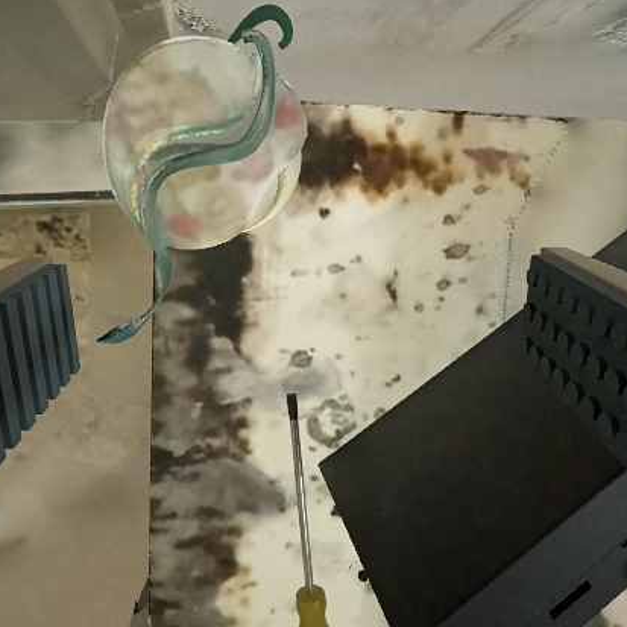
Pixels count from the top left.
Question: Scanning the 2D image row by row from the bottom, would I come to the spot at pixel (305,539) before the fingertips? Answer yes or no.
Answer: yes

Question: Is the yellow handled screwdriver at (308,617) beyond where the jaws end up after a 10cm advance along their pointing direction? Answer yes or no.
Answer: yes

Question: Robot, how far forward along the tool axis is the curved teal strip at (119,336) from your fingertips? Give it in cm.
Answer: 14.1cm

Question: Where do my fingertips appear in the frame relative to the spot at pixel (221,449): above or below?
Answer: above

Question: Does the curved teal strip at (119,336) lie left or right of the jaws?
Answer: left

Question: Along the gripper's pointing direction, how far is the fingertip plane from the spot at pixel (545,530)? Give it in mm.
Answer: 62mm

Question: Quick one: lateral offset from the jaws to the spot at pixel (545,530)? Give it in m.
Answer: right: 0.092m

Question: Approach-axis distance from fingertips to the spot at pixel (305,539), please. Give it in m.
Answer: 0.185m

